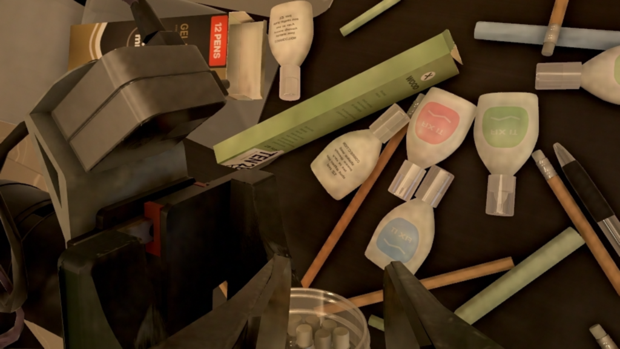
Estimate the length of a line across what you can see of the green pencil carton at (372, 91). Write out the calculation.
True size ~ 18.6 cm
Opposite edges: (224, 165), (457, 49)
Apparent size = sqrt((457 - 224)**2 + (165 - 49)**2) = 260 px
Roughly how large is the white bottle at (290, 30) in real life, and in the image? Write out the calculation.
True size ~ 5.2 cm
Opposite edges: (290, 1), (290, 64)
Apparent size = 64 - 1 = 63 px
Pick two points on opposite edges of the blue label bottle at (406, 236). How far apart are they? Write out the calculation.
True size ~ 3.8 cm
Opposite edges: (380, 222), (429, 250)
Apparent size = sqrt((429 - 380)**2 + (250 - 222)**2) = 56 px
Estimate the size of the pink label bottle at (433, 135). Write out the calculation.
True size ~ 5.3 cm
Opposite edges: (418, 166), (454, 94)
Apparent size = sqrt((454 - 418)**2 + (166 - 94)**2) = 80 px
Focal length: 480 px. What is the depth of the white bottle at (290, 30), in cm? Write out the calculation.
Distance = focal length * true size / apparent size = 480 * 5.2 / 63 = 39.6 cm
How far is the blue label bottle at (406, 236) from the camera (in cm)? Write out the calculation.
Distance = focal length * true size / apparent size = 480 * 3.8 / 56 = 32.6 cm
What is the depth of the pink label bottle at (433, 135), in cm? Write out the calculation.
Distance = focal length * true size / apparent size = 480 * 5.3 / 80 = 31.8 cm
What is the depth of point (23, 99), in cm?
47.2
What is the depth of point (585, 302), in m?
0.283
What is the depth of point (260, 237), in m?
0.209
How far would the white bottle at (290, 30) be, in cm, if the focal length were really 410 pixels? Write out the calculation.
Distance = focal length * true size / apparent size = 410 * 5.2 / 63 = 33.8 cm
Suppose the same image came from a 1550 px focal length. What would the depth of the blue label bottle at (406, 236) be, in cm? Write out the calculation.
Distance = focal length * true size / apparent size = 1550 * 3.8 / 56 = 105.2 cm
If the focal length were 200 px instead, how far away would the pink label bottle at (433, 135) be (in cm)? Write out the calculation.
Distance = focal length * true size / apparent size = 200 * 5.3 / 80 = 13.2 cm
